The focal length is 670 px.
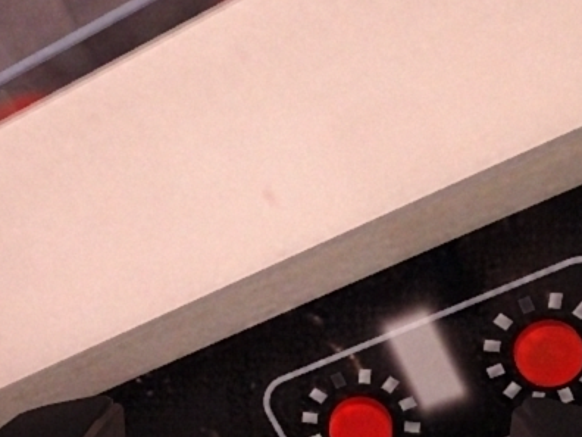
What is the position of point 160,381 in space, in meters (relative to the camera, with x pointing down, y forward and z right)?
(0.031, 0.128, -0.025)

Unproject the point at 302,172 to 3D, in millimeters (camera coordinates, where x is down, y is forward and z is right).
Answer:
(-8, 119, 2)

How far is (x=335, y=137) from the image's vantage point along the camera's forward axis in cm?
11.7

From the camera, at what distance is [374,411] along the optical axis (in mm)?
121

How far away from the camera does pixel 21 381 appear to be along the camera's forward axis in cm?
13.5

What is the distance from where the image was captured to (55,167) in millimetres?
124

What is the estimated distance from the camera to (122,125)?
121 mm

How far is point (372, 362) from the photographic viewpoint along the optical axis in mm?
122

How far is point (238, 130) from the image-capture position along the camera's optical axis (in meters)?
0.119

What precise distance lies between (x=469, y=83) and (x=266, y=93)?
35 mm

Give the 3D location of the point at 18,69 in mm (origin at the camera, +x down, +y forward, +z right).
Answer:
(-19, 88, -35)

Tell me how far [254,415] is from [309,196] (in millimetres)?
44

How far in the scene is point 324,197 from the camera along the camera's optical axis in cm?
12.0

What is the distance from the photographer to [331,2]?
0.366ft

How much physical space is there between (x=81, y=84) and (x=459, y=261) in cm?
7.3

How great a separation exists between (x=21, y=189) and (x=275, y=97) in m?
0.051

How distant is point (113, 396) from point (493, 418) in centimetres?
7.2
